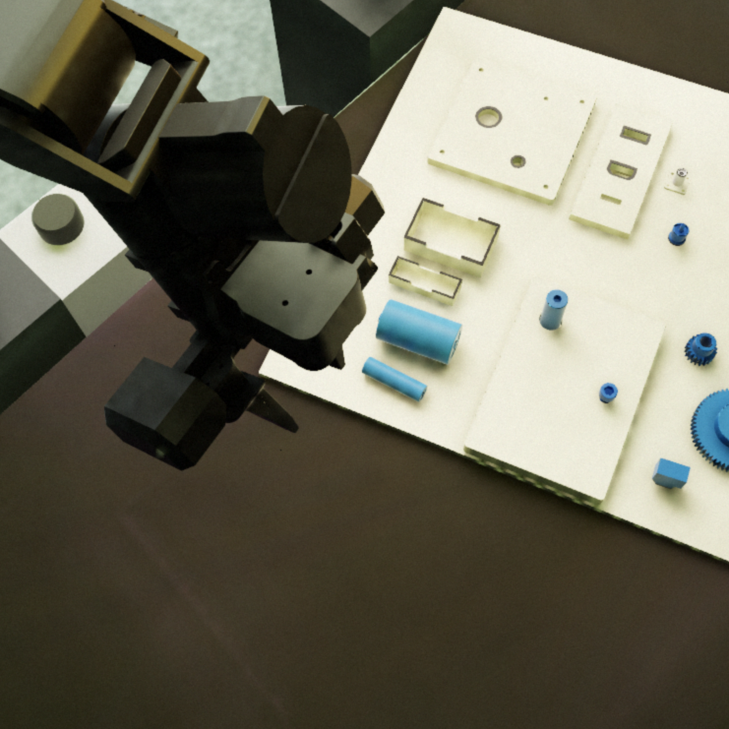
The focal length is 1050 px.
Query: Give me the difference in range between pixel (85, 266) and the blue round toothed disc near (722, 416), the first being farther.
(a) 713 millimetres
(b) 1038 millimetres
Result: a
Query: Using depth, how far is the thin blue cylinder near (416, 387) from the blue large cylinder near (407, 322)?
(a) 30 millimetres
(b) 19 millimetres
(c) 49 millimetres
Result: c
Query: distance from camera to the thin blue cylinder near (416, 387)?
(a) 1644 millimetres
(b) 784 millimetres
Result: b
